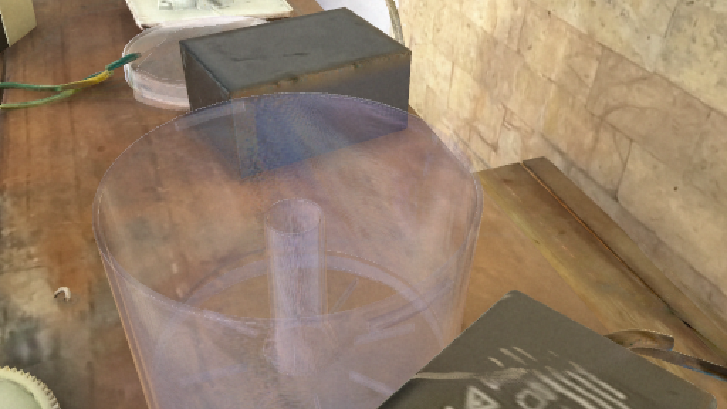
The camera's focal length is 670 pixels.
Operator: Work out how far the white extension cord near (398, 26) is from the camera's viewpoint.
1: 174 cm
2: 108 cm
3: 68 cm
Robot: 3
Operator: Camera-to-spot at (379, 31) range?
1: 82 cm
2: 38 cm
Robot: 2
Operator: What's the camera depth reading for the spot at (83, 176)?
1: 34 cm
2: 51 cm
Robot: 1
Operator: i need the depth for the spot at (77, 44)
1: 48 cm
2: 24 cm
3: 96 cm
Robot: 1
